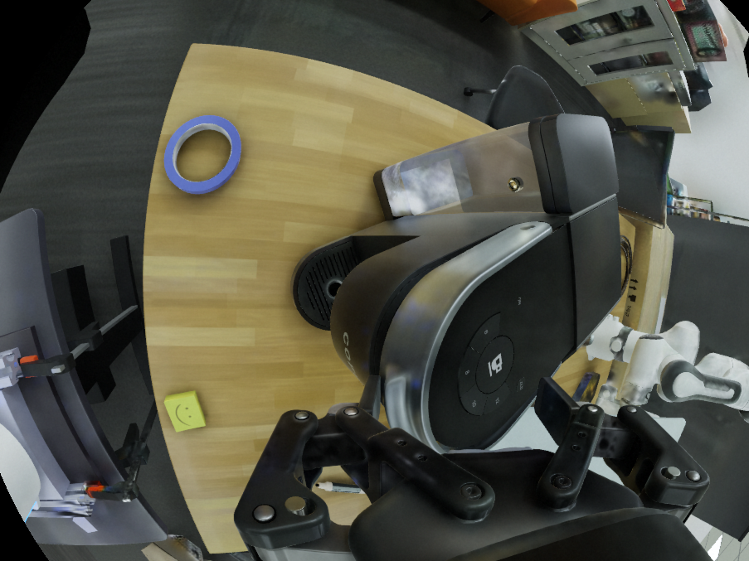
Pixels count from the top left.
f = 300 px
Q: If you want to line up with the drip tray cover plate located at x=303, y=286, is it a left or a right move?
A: left
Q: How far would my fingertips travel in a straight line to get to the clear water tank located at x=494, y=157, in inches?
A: 7.3
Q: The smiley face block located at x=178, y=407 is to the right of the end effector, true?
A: no
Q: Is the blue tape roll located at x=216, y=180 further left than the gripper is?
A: yes
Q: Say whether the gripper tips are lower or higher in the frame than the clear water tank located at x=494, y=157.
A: lower
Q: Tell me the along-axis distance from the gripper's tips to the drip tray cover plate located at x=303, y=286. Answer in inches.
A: 8.4
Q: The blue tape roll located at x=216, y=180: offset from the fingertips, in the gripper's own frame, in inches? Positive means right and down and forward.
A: [-10.3, -6.6, 6.2]
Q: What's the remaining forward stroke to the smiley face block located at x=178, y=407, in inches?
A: 5.0
